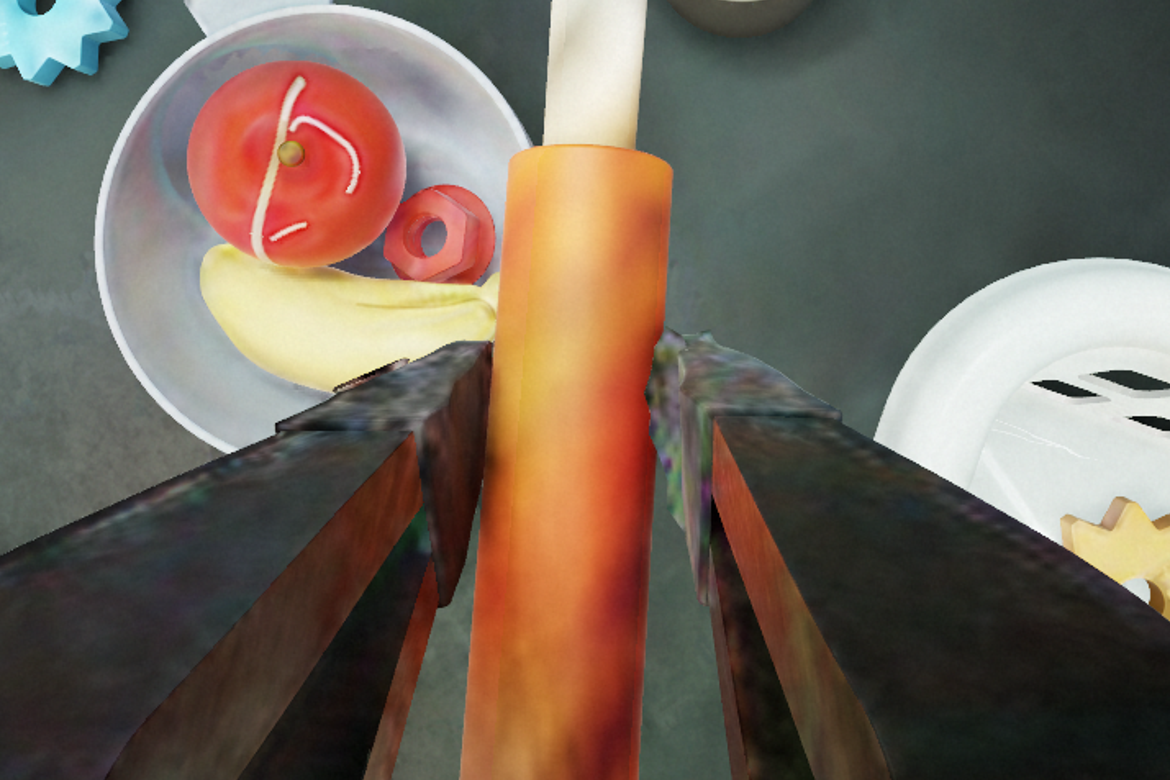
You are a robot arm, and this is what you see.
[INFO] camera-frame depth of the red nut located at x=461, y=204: 28.7 cm
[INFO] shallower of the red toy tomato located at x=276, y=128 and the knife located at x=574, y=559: The knife
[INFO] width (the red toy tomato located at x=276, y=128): 5.5 cm
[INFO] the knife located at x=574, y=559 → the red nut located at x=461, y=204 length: 20.0 cm
